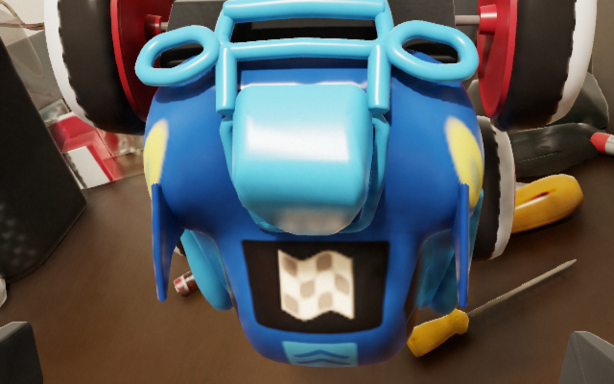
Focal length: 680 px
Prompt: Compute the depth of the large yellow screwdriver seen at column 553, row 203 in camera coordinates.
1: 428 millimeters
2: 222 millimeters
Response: 1

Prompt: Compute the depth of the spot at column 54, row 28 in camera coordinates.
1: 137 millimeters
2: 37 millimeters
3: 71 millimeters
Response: 1

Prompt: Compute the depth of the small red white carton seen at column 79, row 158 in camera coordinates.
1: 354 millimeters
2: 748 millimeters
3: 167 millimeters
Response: 2

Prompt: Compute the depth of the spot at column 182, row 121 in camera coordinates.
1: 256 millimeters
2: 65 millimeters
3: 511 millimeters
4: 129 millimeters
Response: 4

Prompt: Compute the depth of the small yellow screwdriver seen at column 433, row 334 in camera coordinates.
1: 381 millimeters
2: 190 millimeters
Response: 1

